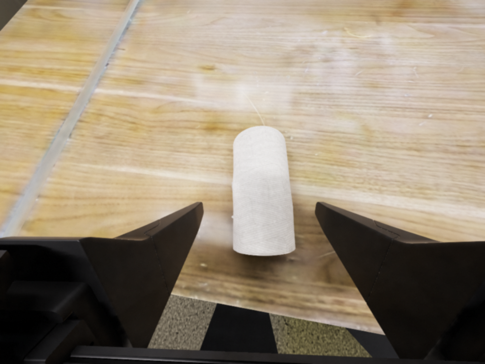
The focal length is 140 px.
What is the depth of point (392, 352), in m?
0.393
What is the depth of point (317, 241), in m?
0.135
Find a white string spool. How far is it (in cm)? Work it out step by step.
Location: (271, 198)
Edges: (258, 126), (264, 255)
Size in the image = sqrt((264 - 258)**2 + (255 - 126)**2) = 129 px
Real size ~ 9.5 cm
Depth = focal length * real size / size in the image = 140 * 9.5 / 129 = 10.3 cm
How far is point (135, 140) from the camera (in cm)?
17.3
